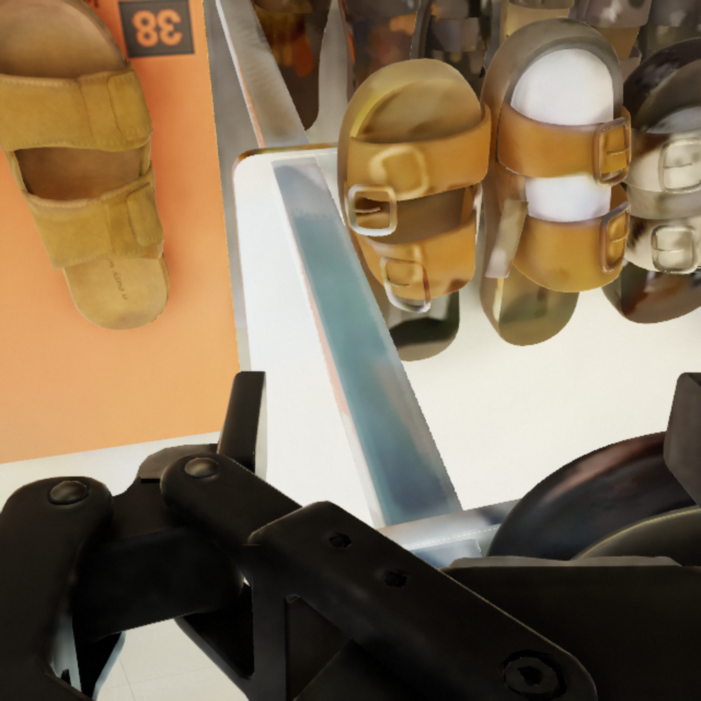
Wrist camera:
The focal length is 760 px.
**How far is the tan buckle sandal near (413,208) away from the spot at (654,106)?
(A) 9.1 centimetres
(B) 18.6 centimetres**
(B)

**What's the spatial distance between the spot at (308,362) and the spot at (405,617)?
(A) 59.3 centimetres
(B) 32.1 centimetres
(C) 109.3 centimetres**
(A)

**Has the tan buckle sandal near (413,208) got more than 28 centimetres of space between it and the camera?
(A) No
(B) Yes**
(B)

**How far does the spot at (308,362) lie from the point of view of this shot?
(A) 27.7 centimetres
(B) 17.9 centimetres
(C) 66.9 centimetres
(D) 43.1 centimetres**
(C)

**Is the spot at (405,617) or is the spot at (654,106) the farther one from the camera?
(A) the spot at (405,617)
(B) the spot at (654,106)**
(B)

